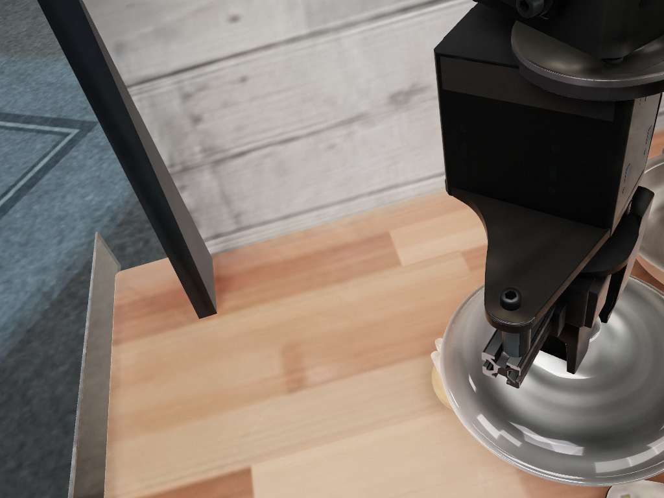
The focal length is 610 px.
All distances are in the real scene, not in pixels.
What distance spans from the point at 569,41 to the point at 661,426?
12.7 centimetres

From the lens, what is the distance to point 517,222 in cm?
15.7

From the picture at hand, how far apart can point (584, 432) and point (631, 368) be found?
0.027m

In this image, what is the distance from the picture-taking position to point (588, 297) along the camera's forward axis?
0.516 ft

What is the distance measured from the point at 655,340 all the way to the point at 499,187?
90mm

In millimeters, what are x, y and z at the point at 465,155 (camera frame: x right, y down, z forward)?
(35, -25, 160)

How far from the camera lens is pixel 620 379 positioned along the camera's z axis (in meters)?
0.196

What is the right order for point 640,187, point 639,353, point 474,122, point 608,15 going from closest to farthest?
1. point 608,15
2. point 474,122
3. point 640,187
4. point 639,353

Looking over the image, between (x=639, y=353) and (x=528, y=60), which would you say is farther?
(x=639, y=353)

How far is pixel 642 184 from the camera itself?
0.304 meters

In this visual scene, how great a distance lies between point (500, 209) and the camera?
0.530ft

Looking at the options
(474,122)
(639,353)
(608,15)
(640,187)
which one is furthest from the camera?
(639,353)

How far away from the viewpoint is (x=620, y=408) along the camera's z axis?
0.191m

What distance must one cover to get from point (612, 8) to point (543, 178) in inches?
1.87

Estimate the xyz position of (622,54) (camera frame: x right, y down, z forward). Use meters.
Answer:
(0.055, -0.037, 0.116)

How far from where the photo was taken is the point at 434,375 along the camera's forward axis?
27.0cm

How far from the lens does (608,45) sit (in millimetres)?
115

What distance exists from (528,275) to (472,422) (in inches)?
3.21

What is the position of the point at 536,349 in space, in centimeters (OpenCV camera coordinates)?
(5.3, 2.6, 15.9)

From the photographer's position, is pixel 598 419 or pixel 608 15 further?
pixel 598 419

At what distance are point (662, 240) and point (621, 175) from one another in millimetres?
193

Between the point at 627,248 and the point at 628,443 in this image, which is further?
the point at 628,443

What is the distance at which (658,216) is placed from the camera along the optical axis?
1.019ft
